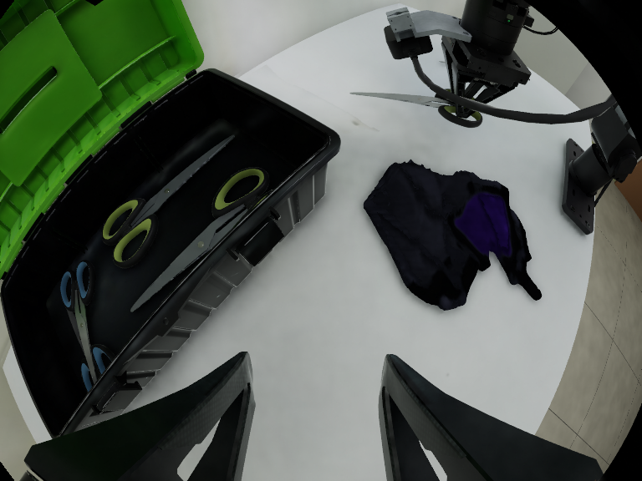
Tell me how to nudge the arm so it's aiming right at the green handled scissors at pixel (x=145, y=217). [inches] left 7.6 / up 0.9
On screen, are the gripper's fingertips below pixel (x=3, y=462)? no
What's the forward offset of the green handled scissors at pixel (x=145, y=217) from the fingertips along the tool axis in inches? 6.8
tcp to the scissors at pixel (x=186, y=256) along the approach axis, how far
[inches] 5.8
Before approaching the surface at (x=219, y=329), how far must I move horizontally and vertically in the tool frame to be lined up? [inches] left 3.5 / down 2.8
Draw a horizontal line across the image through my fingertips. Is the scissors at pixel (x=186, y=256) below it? no
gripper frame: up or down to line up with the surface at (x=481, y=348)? down
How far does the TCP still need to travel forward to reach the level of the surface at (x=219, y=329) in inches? 4.5
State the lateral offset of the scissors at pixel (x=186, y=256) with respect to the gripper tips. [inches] left 5.0
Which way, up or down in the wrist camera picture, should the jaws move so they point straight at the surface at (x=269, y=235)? up
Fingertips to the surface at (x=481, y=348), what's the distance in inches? 8.3
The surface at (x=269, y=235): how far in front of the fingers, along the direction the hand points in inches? 3.9
